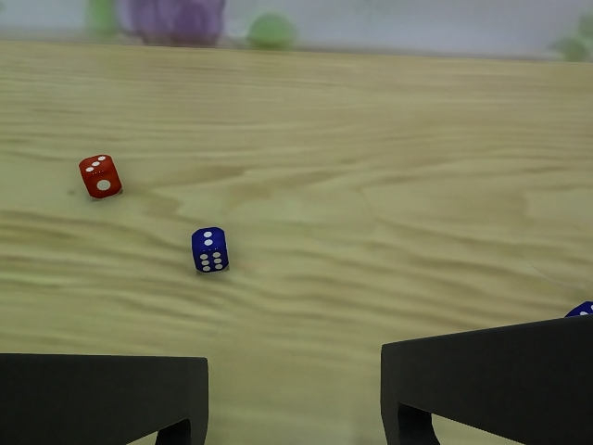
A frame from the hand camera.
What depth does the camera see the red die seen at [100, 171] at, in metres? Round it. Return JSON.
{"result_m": 0.18}
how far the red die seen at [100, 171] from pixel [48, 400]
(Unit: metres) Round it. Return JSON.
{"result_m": 0.16}
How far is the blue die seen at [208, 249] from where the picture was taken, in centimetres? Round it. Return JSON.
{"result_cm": 15}
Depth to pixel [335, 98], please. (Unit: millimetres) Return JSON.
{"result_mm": 255}
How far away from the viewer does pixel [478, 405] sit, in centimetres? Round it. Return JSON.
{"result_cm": 4}
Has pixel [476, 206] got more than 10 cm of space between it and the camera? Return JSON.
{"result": true}
